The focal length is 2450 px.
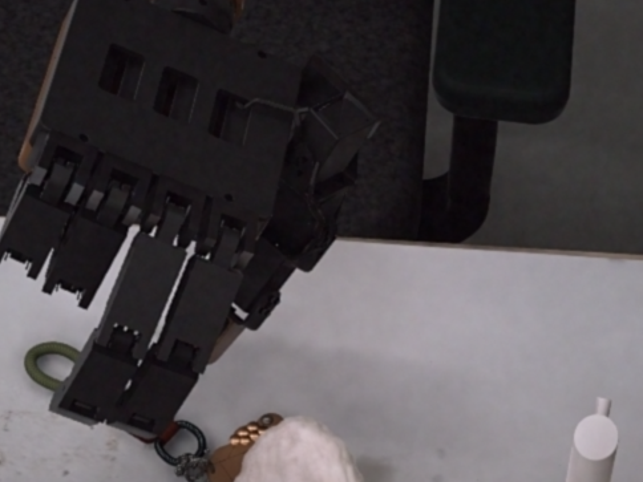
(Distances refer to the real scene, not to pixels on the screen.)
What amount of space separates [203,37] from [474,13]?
11.02 inches

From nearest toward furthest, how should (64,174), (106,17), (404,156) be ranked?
(64,174) < (106,17) < (404,156)

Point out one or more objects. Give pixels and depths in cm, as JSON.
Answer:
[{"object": "white stand", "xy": [601, 450], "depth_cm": 108.5}]

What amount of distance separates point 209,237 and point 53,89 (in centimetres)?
10.9

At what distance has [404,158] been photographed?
1.781m

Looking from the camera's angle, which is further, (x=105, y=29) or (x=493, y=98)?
(x=493, y=98)

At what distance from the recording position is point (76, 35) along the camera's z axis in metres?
1.243

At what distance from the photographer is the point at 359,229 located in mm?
1738

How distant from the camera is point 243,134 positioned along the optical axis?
49.44 inches

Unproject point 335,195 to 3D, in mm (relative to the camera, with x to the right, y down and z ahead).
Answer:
(7, -24, 1299)

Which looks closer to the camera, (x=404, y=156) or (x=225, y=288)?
(x=225, y=288)

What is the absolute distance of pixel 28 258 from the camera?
1217 millimetres

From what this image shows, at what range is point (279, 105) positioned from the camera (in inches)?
49.70

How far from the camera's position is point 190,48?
1.272 metres

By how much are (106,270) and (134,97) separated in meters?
0.091

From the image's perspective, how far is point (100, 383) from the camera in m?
1.218

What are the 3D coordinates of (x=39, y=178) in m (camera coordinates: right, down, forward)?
(-0.136, -0.030, 1.179)

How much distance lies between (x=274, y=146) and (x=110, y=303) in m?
0.124
